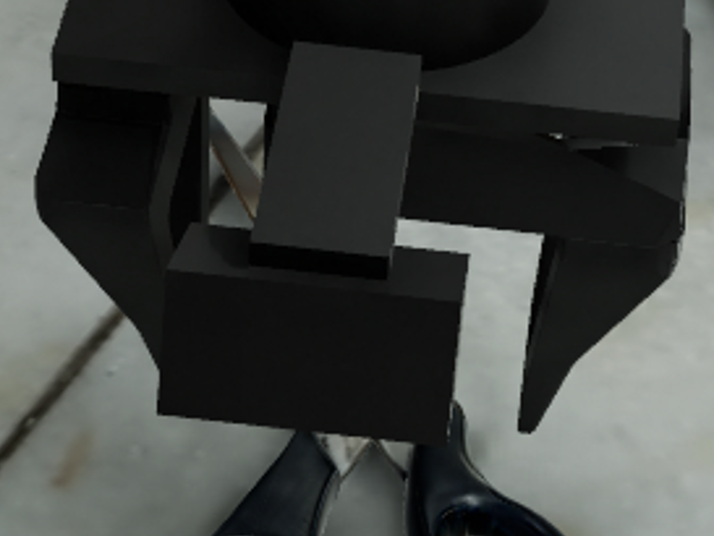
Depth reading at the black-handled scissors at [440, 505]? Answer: Somewhere near 50.6 cm.
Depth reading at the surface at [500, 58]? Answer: Somewhere near 44.1 cm.
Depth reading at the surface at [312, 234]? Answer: Somewhere near 38.4 cm.
